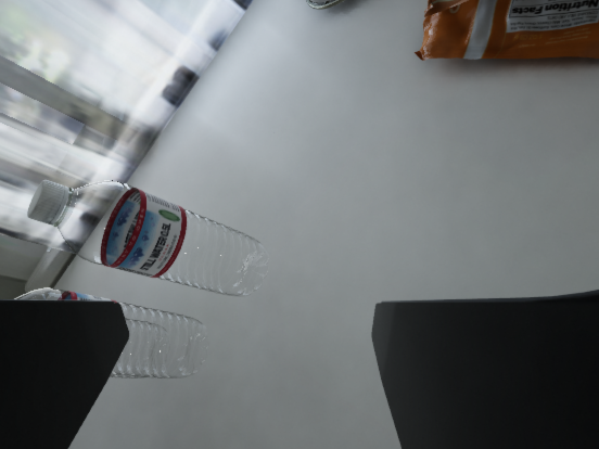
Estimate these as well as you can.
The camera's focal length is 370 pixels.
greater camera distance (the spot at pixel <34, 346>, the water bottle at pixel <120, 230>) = The water bottle at pixel <120, 230>.
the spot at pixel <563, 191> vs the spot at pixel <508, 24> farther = The spot at pixel <508, 24>.
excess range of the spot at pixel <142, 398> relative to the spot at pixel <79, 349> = 36.2 cm.
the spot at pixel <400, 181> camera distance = 29.7 cm.
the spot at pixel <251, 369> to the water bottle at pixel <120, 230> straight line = 16.9 cm.
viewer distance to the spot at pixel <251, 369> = 33.6 cm.
